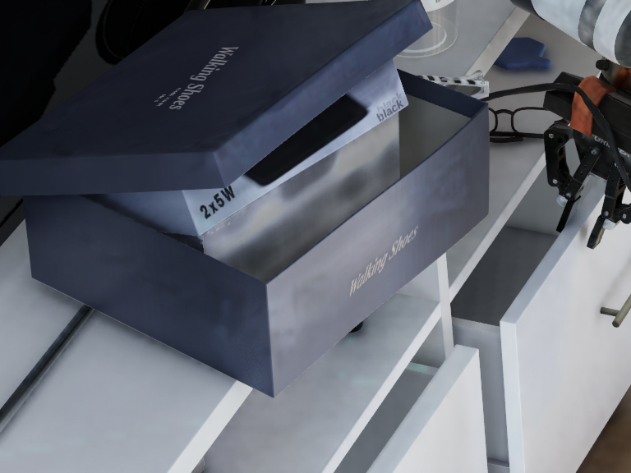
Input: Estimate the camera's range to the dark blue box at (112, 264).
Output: About 2.85 m from the camera.
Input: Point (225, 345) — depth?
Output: It's about 2.80 m away.
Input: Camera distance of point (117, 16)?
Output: The depth is 3.08 m.
